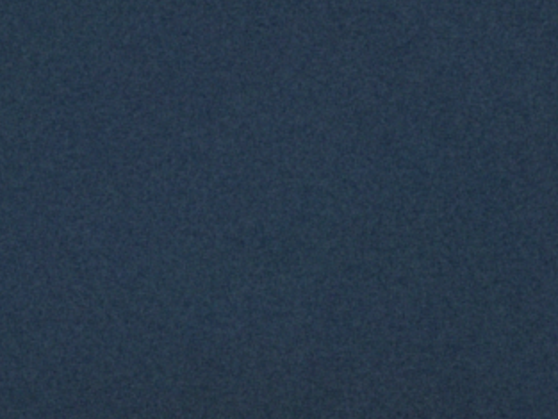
Straight-line distance, the surface at (332, 355) to the surface at (337, 378): 0.4 centimetres.
The surface at (478, 207) is at a depth of 66.7 centimetres.
Measured from the camera, the surface at (530, 45) is 67.8 centimetres away.
The surface at (489, 286) is at a depth of 66.0 centimetres.
The surface at (332, 355) has a depth from the camera of 65.8 centimetres.
The z-distance from the camera to the surface at (337, 378) is 65.6 centimetres.
